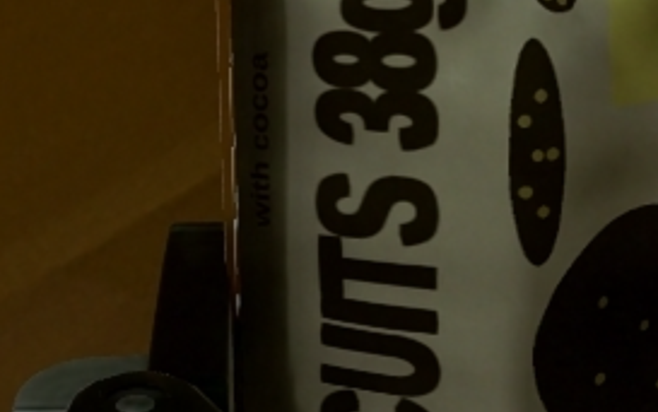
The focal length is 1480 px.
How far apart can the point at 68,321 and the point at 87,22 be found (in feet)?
0.19

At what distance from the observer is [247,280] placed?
0.15 meters

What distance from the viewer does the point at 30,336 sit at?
0.927 feet

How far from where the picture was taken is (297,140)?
5.82 inches

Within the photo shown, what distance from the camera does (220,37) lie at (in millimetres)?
145

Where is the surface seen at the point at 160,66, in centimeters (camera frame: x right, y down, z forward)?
(-3.0, -2.5, 26.5)

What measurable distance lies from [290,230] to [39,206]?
135 mm

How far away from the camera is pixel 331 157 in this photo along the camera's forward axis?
14.7 centimetres

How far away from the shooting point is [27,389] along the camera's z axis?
13.4cm

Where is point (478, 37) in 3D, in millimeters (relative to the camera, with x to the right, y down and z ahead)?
(14, -16, 142)

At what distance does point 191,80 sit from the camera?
0.27 m

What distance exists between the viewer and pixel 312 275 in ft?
0.49

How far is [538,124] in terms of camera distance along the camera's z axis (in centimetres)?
14.0

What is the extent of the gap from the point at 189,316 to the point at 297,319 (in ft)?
0.04

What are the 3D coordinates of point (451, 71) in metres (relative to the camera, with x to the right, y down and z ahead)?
(0.012, -0.013, 0.142)

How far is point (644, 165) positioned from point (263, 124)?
0.126ft
